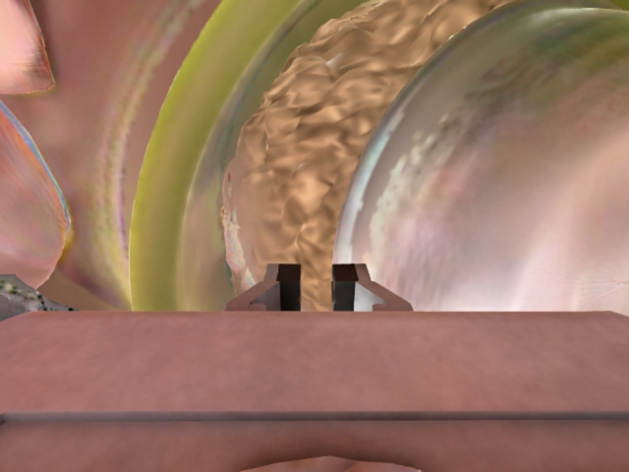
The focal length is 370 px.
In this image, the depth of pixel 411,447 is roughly 7.6 centimeters.
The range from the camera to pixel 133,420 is 8.1 centimeters.
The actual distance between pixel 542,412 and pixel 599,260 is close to 9.4 centimeters.
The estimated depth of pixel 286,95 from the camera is 17.7 centimeters.
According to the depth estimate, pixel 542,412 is 8.2 centimeters from the camera.
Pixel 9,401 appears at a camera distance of 8.2 centimeters.
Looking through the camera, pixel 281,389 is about 8.6 centimeters away.
